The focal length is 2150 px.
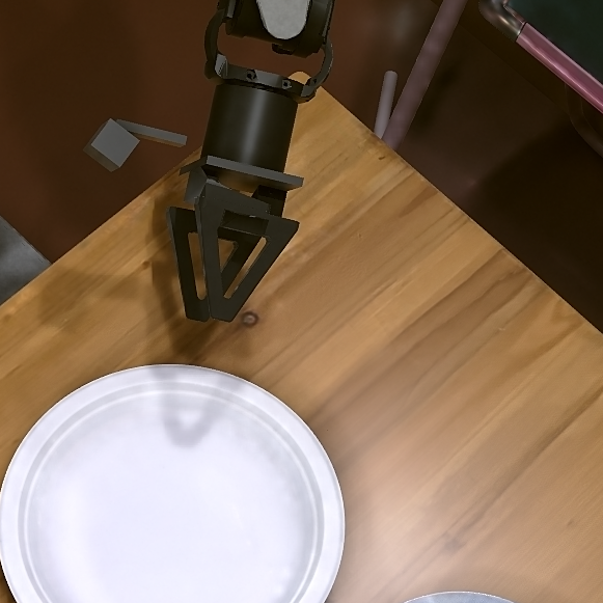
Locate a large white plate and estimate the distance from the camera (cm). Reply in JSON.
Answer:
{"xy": [101, 480], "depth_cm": 147.4}

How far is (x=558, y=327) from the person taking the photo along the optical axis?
155.6cm

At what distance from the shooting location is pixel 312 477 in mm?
1467

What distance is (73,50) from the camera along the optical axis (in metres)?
2.460

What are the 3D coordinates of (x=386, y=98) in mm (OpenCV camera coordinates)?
(97, -231, 2441)

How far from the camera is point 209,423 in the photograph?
4.917ft

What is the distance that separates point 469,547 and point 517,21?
0.556 meters

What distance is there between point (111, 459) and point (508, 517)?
0.276 metres

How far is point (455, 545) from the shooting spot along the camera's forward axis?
147.0 cm

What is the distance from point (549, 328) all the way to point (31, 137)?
99.4cm

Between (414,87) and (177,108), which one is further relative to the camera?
(177,108)

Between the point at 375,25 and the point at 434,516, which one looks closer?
the point at 434,516

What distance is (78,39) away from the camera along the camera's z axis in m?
2.467

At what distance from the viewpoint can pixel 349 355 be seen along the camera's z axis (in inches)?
60.35

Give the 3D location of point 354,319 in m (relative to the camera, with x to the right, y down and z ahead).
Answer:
(0.038, 0.013, 1.547)

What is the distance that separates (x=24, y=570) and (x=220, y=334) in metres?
0.229

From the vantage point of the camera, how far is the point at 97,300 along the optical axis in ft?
5.051

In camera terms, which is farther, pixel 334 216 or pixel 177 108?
pixel 177 108
